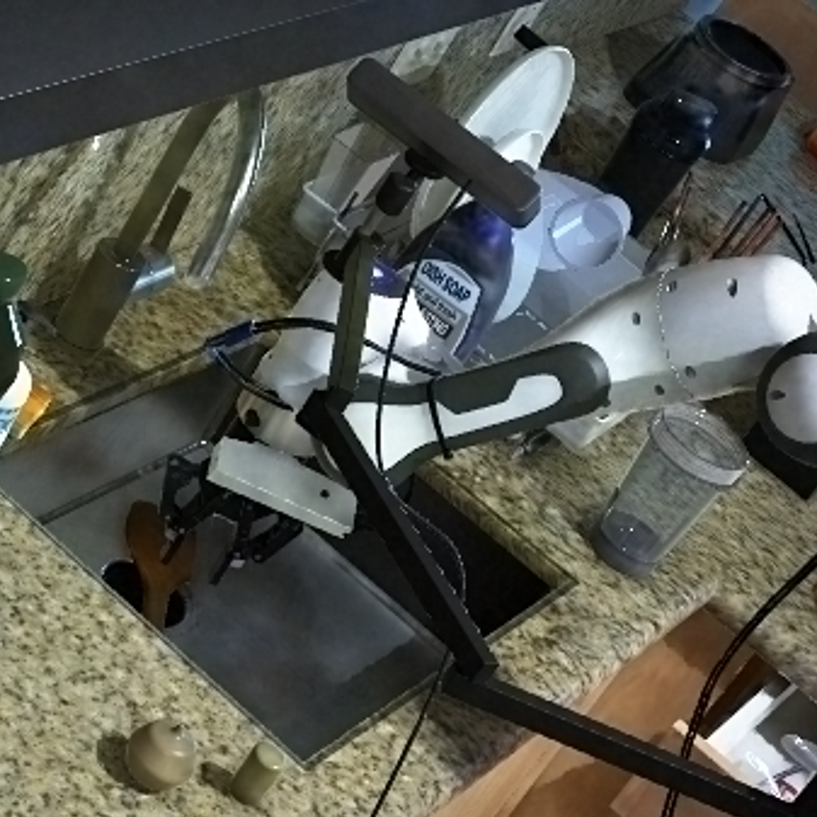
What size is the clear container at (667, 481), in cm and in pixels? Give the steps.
Real span ≈ 17.7 cm
Opposite edges: (595, 552), (722, 422)
Apparent span = √((722 − 595)² + (552 − 422)²) = 182 px
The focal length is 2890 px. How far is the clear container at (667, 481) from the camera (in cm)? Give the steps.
Depth = focal length × real span / apparent span = 2890 × 17.7 / 182 = 281.1 cm
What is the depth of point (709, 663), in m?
2.975
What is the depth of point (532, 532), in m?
2.823
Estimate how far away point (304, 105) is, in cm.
293.2
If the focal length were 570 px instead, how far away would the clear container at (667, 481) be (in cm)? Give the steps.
Depth = focal length × real span / apparent span = 570 × 17.7 / 182 = 55.4 cm
